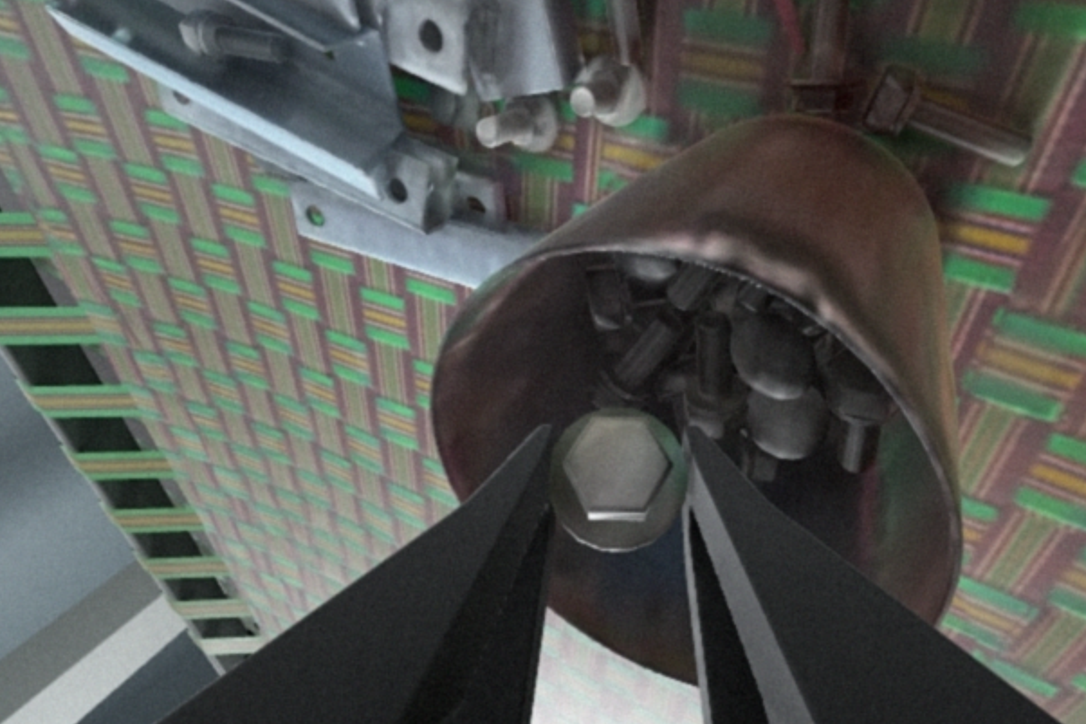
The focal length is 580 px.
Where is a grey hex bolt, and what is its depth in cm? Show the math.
Pixel: (603, 486)
Edge pixels: (617, 408), (617, 550)
Size in the image = 550 - 408 = 142 px
Physical size ≈ 2.4 cm
Depth = focal length × physical size / size in the image = 580 × 2.4 / 142 = 9.8 cm
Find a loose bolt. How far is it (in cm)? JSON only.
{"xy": [540, 132], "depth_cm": 23.5}
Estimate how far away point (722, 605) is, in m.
0.093
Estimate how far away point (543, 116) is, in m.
0.232
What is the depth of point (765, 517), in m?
0.074
